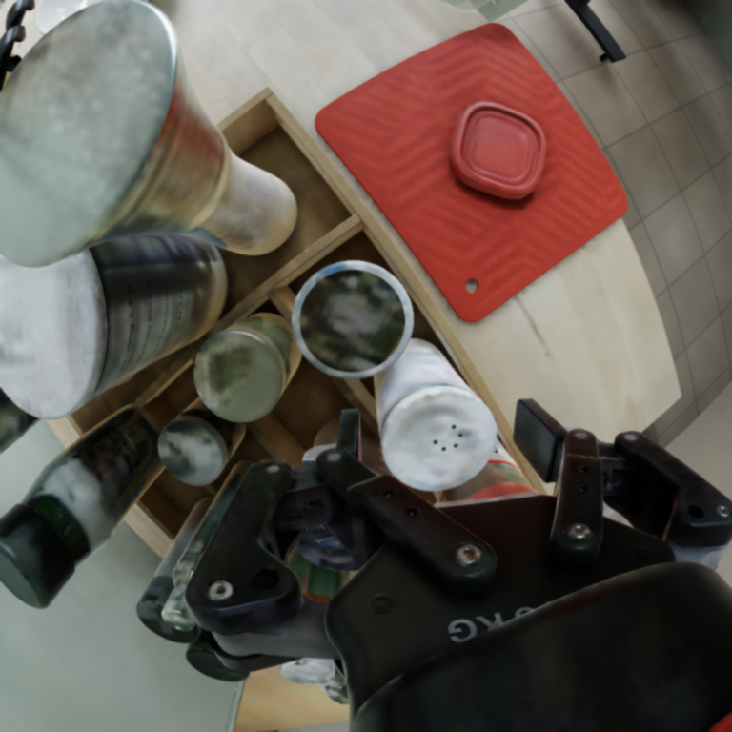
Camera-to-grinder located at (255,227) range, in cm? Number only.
17.4
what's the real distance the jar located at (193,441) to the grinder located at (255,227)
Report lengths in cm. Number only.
12.5
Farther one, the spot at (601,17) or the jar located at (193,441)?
spot at (601,17)
